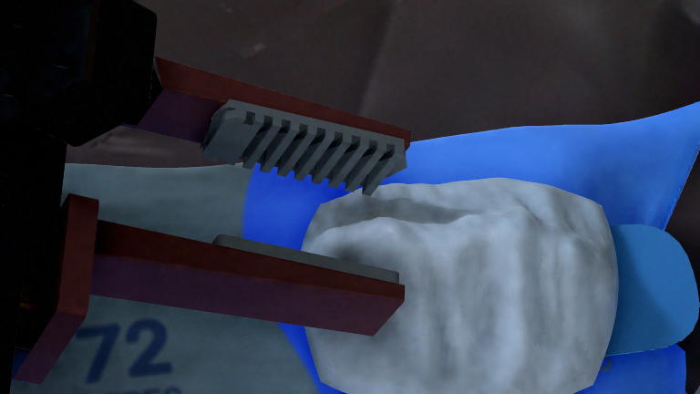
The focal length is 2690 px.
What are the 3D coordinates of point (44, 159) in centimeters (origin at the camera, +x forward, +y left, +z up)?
(54.2, 6.2, 0.8)

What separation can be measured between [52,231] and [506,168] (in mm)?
133

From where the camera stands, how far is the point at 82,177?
0.620m

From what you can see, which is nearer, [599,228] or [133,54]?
[133,54]

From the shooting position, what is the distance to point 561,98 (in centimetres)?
69.9

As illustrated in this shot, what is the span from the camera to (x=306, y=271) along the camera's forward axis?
561 mm

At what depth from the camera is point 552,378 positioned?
58.9 cm

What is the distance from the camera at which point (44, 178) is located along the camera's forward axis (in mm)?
540

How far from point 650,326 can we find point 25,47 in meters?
0.162

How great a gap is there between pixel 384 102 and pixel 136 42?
0.178m

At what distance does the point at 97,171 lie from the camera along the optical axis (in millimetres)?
623

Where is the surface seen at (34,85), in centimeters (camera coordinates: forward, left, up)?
(52.1, 6.1, 2.2)

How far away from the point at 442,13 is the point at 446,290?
0.143m

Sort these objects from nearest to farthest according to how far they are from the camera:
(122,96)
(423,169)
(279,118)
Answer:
(122,96), (279,118), (423,169)

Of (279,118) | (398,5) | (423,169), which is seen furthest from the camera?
(398,5)

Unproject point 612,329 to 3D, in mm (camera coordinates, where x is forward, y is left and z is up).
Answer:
(603, -59, -30)

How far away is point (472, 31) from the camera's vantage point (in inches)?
27.83

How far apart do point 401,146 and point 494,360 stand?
5.1cm

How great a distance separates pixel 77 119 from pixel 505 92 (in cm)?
19.6

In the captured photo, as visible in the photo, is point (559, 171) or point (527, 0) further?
point (527, 0)

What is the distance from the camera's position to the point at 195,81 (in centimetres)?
57.2

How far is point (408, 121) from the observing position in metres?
0.692

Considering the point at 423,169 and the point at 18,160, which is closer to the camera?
the point at 18,160
